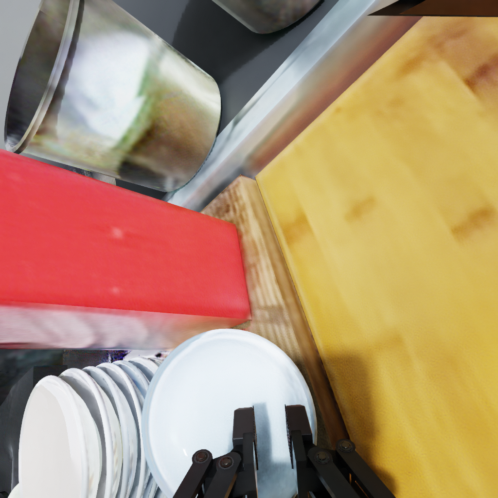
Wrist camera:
**Is the metal container at (120, 118) right of the gripper or left of it?**
left

**Could you work out how far sideways the hand has to go to line up with the surface at (90, 276) in centimetres? Use signs: + is right.**
-8.1

**how to center the jaws on the surface at (326, 281)? left or right, up or down, how much
Use centimetres. Positive means right and down.**
3.9, -3.7

